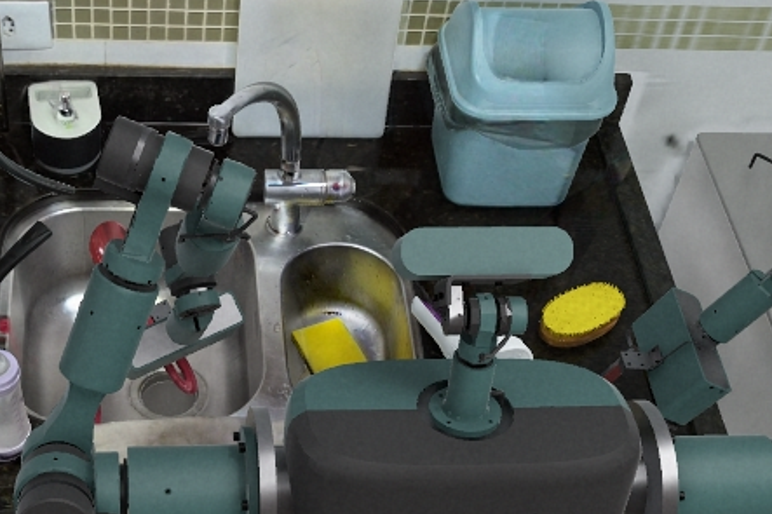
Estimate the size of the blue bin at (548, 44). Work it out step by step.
Physical span ≈ 24.0 cm
Edges: (440, 59), (614, 59)
Span in pixels = 614 − 440 = 174 px
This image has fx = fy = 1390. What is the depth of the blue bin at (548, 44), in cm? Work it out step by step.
Distance = focal length × physical span ÷ span in pixels = 1390 × 24.0 ÷ 174 = 191.7 cm
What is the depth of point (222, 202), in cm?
125.1
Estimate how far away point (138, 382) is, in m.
2.086
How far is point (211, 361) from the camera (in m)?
2.105
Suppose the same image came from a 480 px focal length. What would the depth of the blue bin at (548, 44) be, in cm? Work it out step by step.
Distance = focal length × physical span ÷ span in pixels = 480 × 24.0 ÷ 174 = 66.2 cm
